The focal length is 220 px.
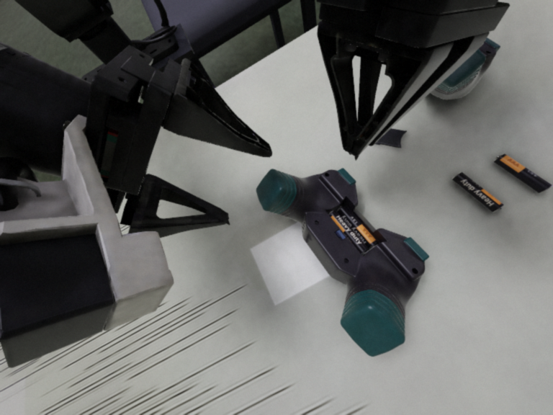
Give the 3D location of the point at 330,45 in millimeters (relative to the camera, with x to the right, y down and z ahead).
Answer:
(31, -93, 126)

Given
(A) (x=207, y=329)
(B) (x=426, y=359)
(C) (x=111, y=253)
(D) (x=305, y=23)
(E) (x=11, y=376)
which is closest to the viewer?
(C) (x=111, y=253)

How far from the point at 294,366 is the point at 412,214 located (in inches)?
7.06

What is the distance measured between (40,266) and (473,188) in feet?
0.945

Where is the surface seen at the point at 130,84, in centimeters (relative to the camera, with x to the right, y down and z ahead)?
(-6.6, -5.6, 10.0)

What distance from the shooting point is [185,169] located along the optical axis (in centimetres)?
30.7

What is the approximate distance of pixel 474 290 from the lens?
0.603 feet

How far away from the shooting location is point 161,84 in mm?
98

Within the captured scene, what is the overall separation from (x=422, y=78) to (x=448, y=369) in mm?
209

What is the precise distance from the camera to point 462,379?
0.167m

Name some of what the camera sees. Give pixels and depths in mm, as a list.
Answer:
- black battery (484,197): 197 mm
- u-shaped gadget (381,328): 135 mm

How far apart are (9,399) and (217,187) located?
0.341 metres

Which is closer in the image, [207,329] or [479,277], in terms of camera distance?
[479,277]

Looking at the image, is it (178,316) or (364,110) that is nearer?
(364,110)

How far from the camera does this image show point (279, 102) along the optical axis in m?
0.306

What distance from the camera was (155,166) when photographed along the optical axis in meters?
0.324

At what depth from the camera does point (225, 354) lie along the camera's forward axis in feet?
0.703

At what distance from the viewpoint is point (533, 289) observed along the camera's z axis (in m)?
0.175
